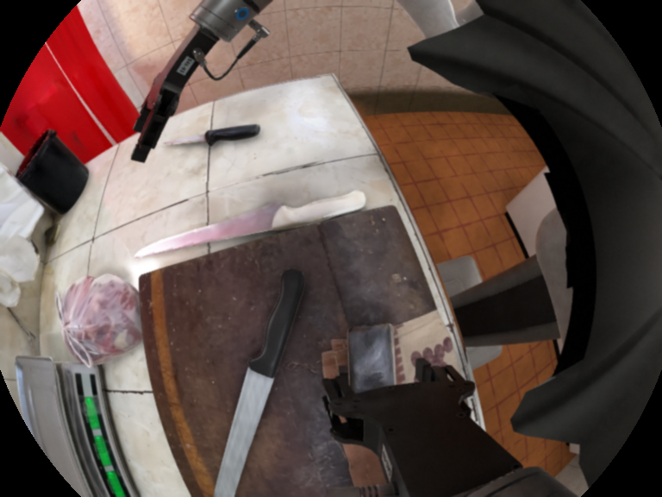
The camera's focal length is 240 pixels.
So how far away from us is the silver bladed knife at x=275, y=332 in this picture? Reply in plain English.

The camera is 9.9 inches from the silver bladed knife at x=275, y=332.

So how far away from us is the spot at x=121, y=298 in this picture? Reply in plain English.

The camera is 10.4 inches from the spot at x=121, y=298.

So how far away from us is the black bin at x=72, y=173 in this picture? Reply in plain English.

The camera is 13.9 inches from the black bin at x=72, y=173.

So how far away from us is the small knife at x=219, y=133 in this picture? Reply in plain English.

The camera is 16.5 inches from the small knife at x=219, y=133.

